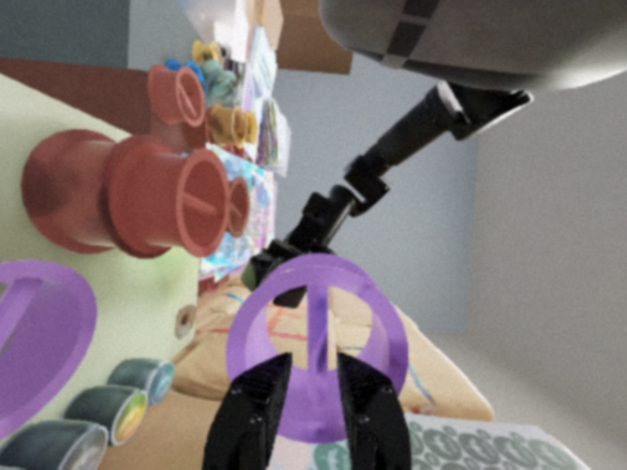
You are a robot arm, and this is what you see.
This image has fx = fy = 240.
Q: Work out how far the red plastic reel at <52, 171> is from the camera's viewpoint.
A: I'd estimate 242 millimeters.
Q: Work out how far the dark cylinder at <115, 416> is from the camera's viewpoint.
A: I'd estimate 285 millimeters.
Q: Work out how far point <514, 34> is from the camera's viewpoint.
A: I'd estimate 192 millimeters.
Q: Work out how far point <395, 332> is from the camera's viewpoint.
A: I'd estimate 178 millimeters.
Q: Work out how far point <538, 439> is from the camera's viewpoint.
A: I'd estimate 347 millimeters.
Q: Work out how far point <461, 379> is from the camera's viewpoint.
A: I'd estimate 504 millimeters.
